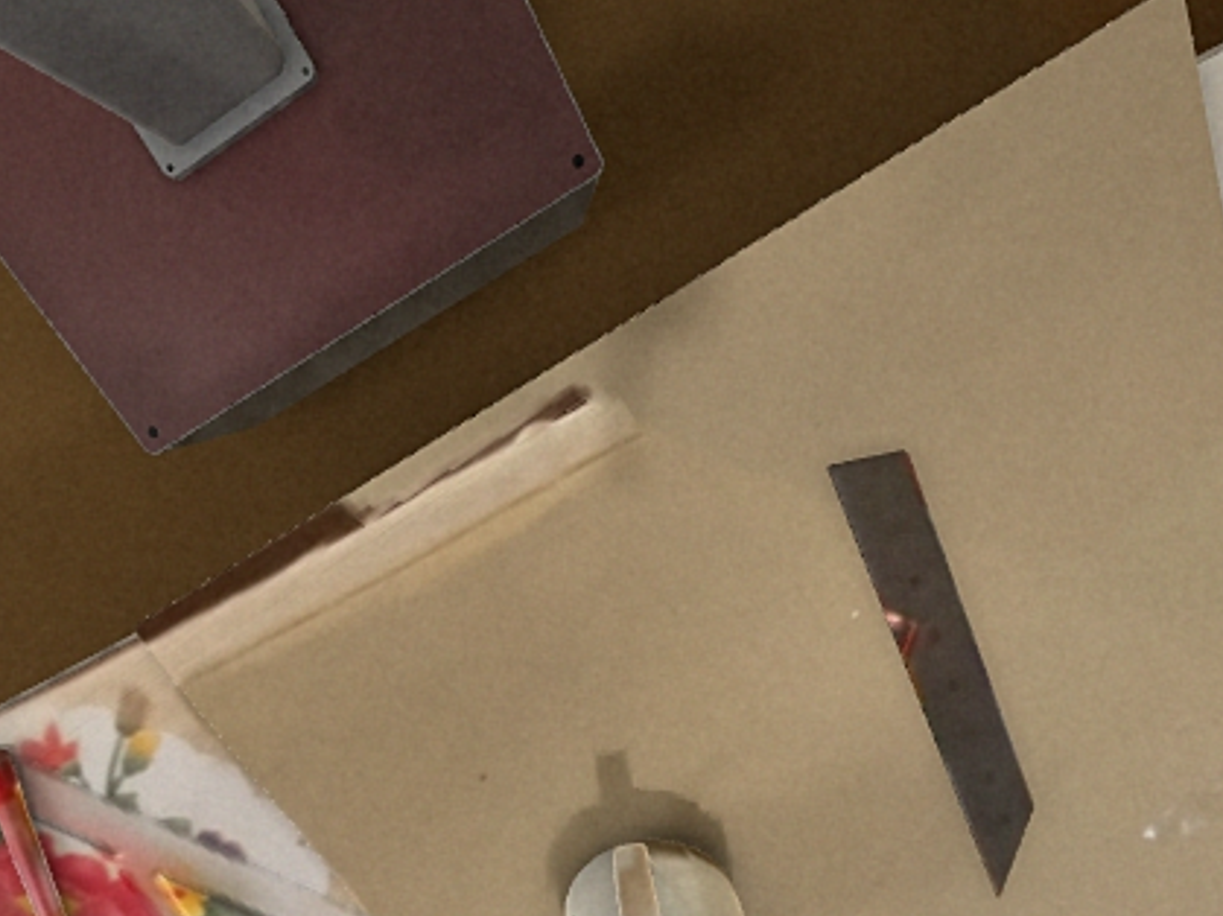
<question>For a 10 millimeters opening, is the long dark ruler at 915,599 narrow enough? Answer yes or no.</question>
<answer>No.</answer>
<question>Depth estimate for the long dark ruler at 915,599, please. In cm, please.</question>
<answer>~25 centimeters.</answer>
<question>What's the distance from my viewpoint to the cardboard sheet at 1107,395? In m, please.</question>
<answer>~0.23 meters.</answer>
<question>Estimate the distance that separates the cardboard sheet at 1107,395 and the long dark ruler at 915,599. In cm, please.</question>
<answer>~10 centimeters.</answer>
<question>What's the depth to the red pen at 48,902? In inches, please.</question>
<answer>~12 inches.</answer>
